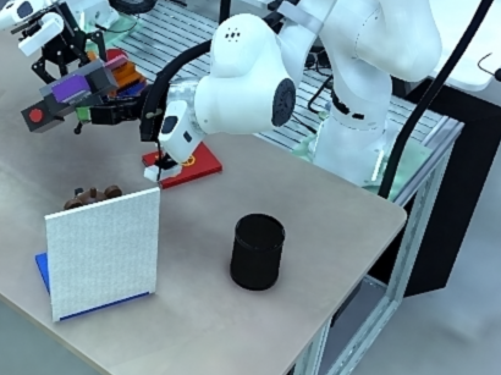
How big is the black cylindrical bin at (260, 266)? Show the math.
Real span ≈ 12.3 cm
Opposite edges: (252, 290), (262, 213)
Span in the image = √((262 - 252)² + (290 - 213)²) = 78 px
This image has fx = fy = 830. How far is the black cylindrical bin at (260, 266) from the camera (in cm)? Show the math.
Depth = focal length × real span / span in the image = 830 × 12.3 / 78 = 130.9 cm
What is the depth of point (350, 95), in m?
1.596
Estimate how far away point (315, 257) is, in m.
1.392
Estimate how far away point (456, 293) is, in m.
2.441
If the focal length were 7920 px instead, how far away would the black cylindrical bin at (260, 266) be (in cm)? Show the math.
Depth = focal length × real span / span in the image = 7920 × 12.3 / 78 = 1248.9 cm
